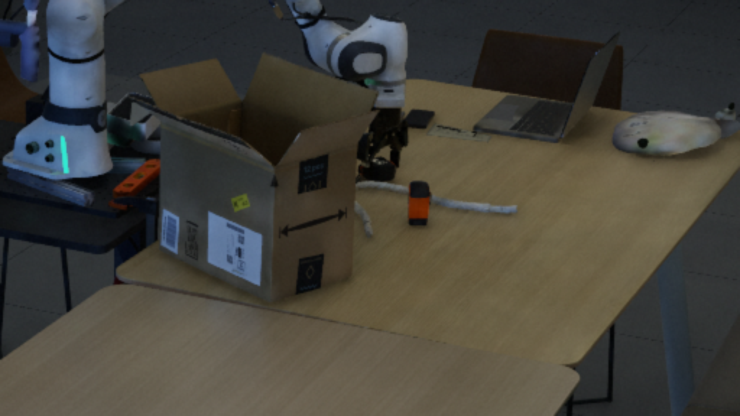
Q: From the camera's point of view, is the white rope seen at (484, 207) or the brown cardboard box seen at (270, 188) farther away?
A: the white rope
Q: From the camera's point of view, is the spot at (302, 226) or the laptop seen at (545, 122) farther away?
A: the laptop seen at (545, 122)
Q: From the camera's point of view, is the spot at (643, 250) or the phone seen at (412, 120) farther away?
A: the phone seen at (412, 120)
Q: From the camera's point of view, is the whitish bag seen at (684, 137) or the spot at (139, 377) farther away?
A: the whitish bag seen at (684, 137)
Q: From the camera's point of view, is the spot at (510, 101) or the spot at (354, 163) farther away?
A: the spot at (510, 101)
